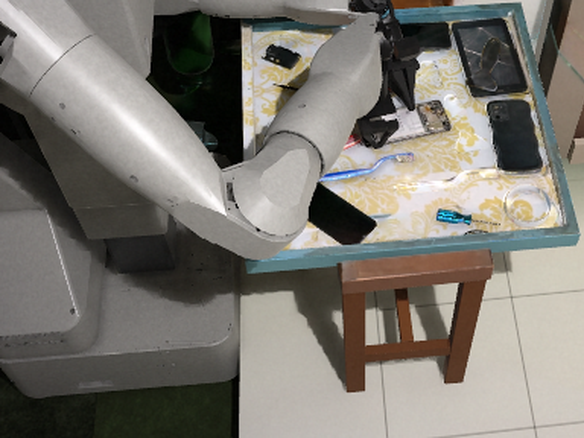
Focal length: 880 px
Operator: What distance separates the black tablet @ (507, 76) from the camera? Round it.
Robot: 1.7 meters
